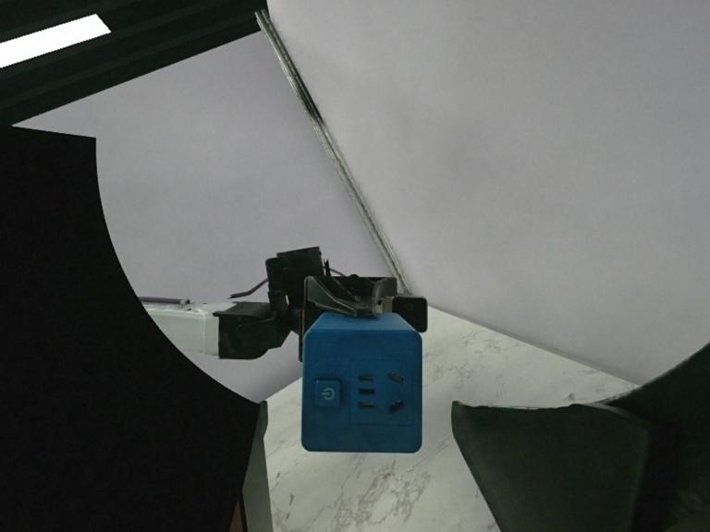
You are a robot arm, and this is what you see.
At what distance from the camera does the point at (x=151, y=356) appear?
~1.4 centimetres.
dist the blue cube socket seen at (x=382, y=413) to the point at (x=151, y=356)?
~12.5 centimetres.
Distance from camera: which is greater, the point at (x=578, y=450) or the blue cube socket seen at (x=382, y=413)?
The blue cube socket seen at (x=382, y=413).
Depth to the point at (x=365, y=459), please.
~31.5 centimetres.
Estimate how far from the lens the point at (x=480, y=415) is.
~8.5 centimetres.
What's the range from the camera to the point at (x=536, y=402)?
~27.1 centimetres.
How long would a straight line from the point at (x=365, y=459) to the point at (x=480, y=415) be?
~30.8 centimetres.
